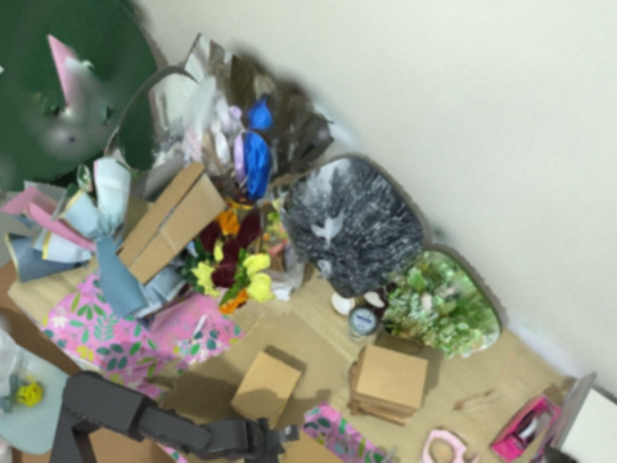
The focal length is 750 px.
Less than 300 cm from the camera: is that where point (x=167, y=103) is? Answer yes or no.
Answer:
yes
Give me the depth of the long cardboard box at (x=198, y=206). Use cm. Leave out the unit.
Answer:
171
How distant is point (x=257, y=97) from point (x=180, y=85) in cm? Leave out the unit.
Answer:
20
Give the depth of point (x=261, y=455) relative to the camera. Use cm. Leave out the unit.
Answer:
153
Camera distance of the pink wrapping sheet at (x=172, y=324) in cm? Leave out the unit.
Answer:
185
